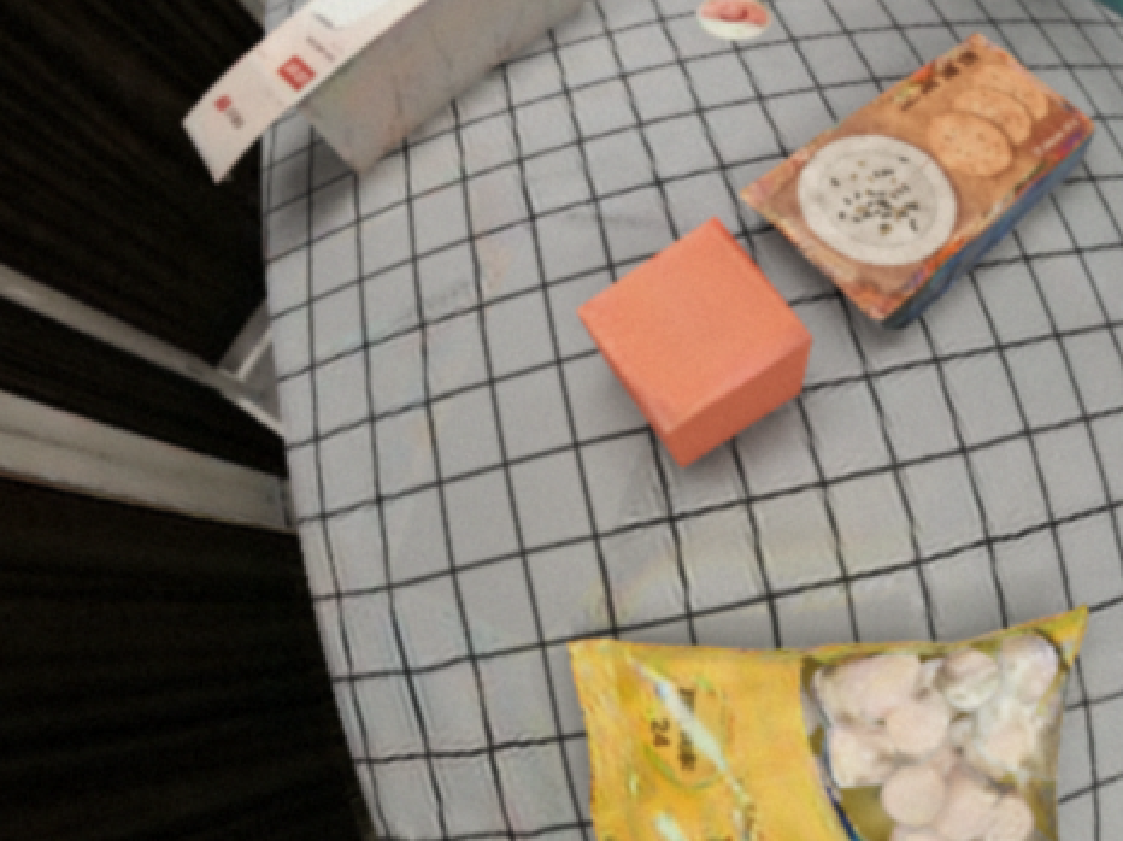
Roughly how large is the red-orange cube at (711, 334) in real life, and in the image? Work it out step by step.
Real span ≈ 7.5 cm
Edges: (626, 391), (776, 291)
Apparent span = √((776 - 626)² + (391 - 291)²) = 180 px
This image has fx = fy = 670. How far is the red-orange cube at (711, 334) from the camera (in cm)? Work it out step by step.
Depth = focal length · real span / apparent span = 670 · 7.5 / 180 = 27.9 cm
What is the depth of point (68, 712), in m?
0.360
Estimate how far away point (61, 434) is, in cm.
36.6
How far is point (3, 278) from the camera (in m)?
0.579
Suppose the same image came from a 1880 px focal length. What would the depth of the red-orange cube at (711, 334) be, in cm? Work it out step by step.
Depth = focal length · real span / apparent span = 1880 · 7.5 / 180 = 78.3 cm
